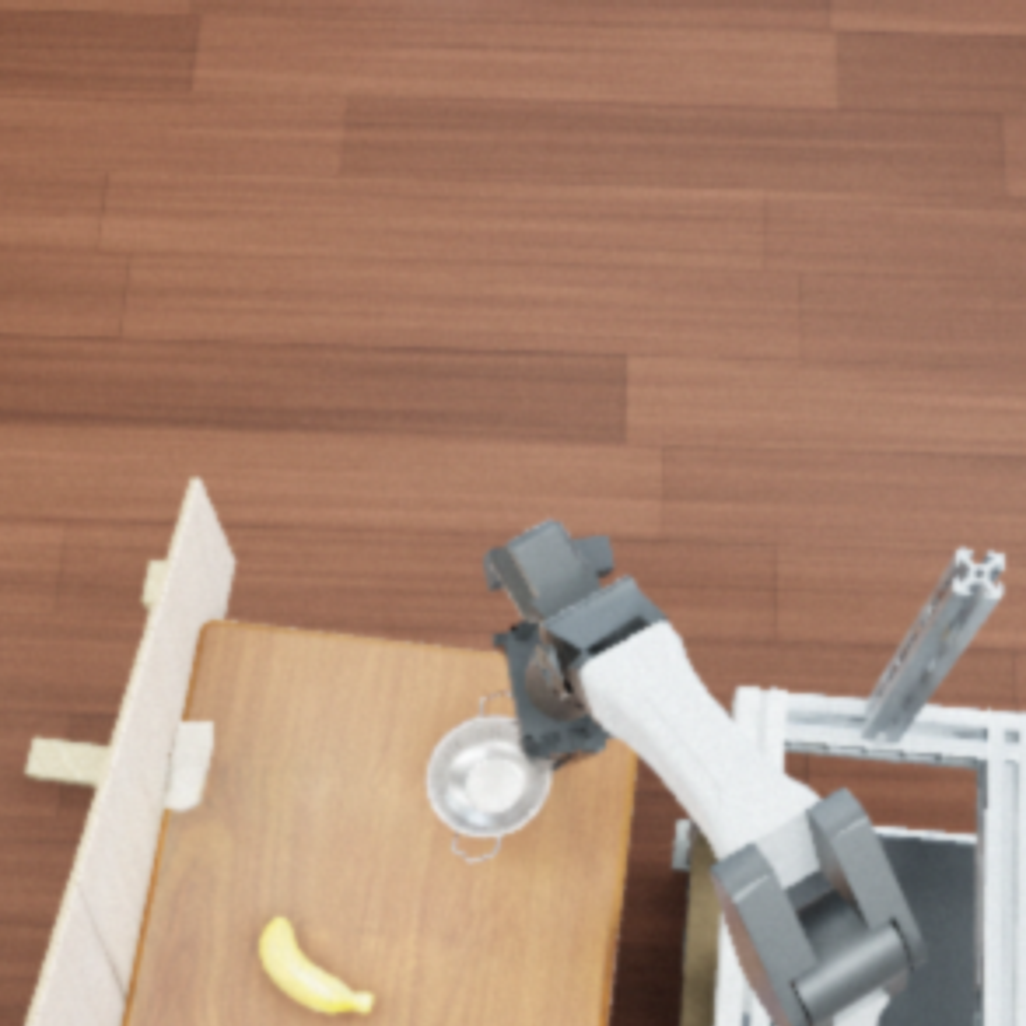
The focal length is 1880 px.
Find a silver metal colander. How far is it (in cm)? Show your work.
Location: (495, 768)
Edges: (445, 735), (525, 822)
Apparent size = √((525 − 445)² + (822 − 735)²) = 118 px
Physical size ≈ 9.2 cm
Distance from the camera = focal length × physical size ÷ apparent size = 1880 × 9.2 ÷ 118 = 146.6 cm
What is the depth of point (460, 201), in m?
2.407
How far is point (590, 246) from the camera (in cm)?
238.0
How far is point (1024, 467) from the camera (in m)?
2.264
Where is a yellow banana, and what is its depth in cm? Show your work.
Location: (278, 961)
Edges: (263, 936), (346, 1010)
Apparent size = √((346 − 263)² + (1010 − 936)²) = 111 px
Physical size ≈ 8.5 cm
Distance from the camera = focal length × physical size ÷ apparent size = 1880 × 8.5 ÷ 111 = 144.0 cm
